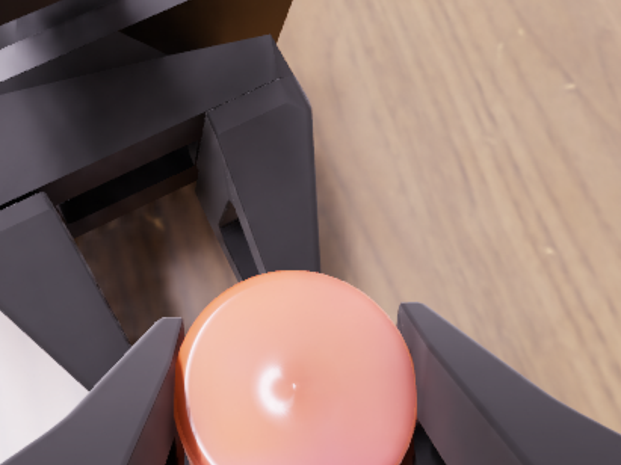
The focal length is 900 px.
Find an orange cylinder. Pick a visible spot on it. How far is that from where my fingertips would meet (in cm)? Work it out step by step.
Where the fingertips would meet: pixel (288, 353), depth ≈ 11.2 cm
Orange cylinder: pixel (266, 375), depth ≈ 9.7 cm
Forward = object depth - fingertip depth = 9.7 - 11.2 = -1.5 cm
Right of the fingertips ≈ -0.3 cm
Down from the fingertips ≈ -0.1 cm
Straight-line distance = √(forward² + right² + down²) = √((-1.5)² + (-0.3)² + (-0.1)²) = 1.5 cm
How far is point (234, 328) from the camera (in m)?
0.099
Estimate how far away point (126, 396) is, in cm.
8.3
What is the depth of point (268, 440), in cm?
9.4
